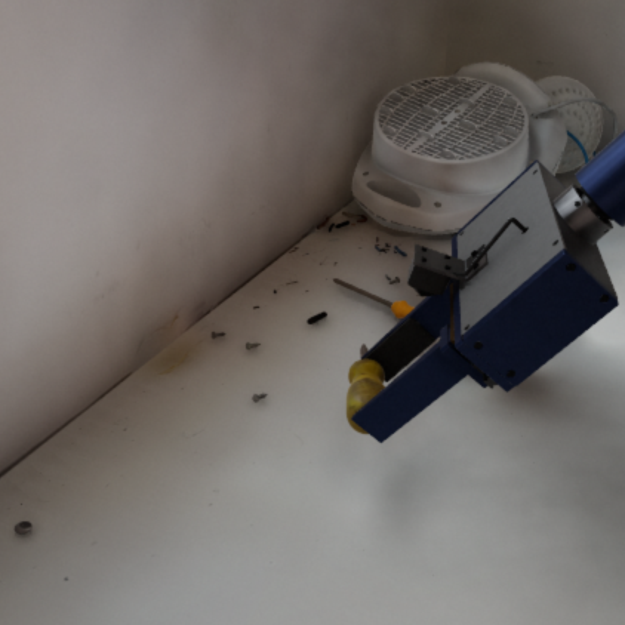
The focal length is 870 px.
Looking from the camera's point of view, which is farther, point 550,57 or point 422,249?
point 550,57

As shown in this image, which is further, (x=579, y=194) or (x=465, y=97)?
(x=465, y=97)

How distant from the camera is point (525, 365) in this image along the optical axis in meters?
0.486

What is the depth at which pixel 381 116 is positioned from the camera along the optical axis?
1052mm

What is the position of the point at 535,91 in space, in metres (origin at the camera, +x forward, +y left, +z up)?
(1.079, -0.284, 0.281)

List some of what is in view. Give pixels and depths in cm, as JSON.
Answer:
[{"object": "white casing cover", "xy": [445, 182], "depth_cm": 99.4}]

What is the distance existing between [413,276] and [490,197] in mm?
503

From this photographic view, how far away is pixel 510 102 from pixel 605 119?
29.4 cm

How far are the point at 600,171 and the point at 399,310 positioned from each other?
36.1cm

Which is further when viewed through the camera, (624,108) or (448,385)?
(624,108)

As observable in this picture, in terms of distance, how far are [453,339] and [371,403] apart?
80mm

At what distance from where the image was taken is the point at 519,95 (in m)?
1.088

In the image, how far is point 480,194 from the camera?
3.304 feet

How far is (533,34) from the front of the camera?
4.146ft

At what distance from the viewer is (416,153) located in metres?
0.989

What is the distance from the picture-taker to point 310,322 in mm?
830

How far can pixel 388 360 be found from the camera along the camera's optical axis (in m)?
0.624

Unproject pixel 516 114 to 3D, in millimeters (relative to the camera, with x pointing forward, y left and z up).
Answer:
(1036, -248, 241)
